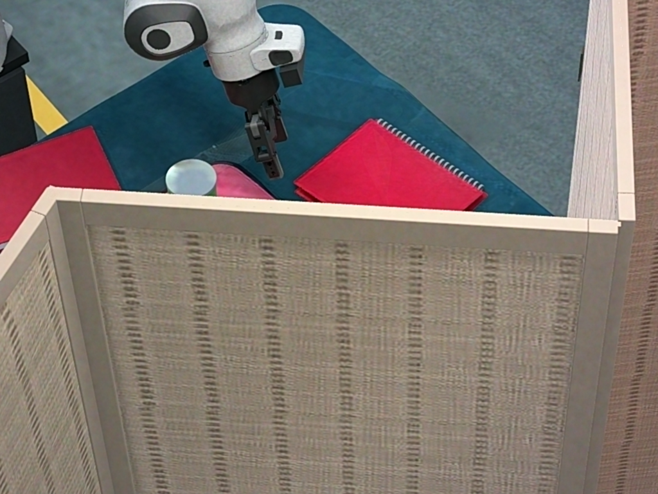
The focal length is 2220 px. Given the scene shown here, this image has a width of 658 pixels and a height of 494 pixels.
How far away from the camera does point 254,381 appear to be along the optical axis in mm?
2183

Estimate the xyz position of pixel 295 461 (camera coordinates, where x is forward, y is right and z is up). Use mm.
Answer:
(2294, -34, -222)

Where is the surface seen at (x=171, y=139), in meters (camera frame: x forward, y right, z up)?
(3.280, -0.233, 0.159)

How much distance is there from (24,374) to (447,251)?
1.312 ft

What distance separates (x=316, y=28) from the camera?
3.414 m

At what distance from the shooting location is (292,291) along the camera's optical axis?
2060 millimetres

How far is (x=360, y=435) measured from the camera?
2.245 metres

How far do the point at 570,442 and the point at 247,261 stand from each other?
40.5 centimetres

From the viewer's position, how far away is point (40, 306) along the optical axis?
2.011 metres

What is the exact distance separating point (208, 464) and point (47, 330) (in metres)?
0.335

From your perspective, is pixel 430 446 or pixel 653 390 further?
pixel 653 390

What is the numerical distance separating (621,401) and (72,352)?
119.6 centimetres

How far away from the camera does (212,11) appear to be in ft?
9.574

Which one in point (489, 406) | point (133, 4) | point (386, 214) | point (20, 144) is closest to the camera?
point (386, 214)

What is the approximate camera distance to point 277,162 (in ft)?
10.005

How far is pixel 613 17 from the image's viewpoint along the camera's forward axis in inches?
82.54

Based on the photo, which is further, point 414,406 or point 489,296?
point 414,406

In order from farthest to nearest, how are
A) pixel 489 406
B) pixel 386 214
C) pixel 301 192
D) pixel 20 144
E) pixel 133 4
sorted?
pixel 20 144 > pixel 301 192 > pixel 133 4 > pixel 489 406 > pixel 386 214

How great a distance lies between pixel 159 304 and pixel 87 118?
1256 millimetres

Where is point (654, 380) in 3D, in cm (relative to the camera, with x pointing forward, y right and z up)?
(308.7, 45.3, -18.6)

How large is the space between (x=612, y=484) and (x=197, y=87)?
86.0 cm

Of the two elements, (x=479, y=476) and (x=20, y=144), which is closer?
(x=479, y=476)

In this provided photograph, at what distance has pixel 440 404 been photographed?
2.188 metres
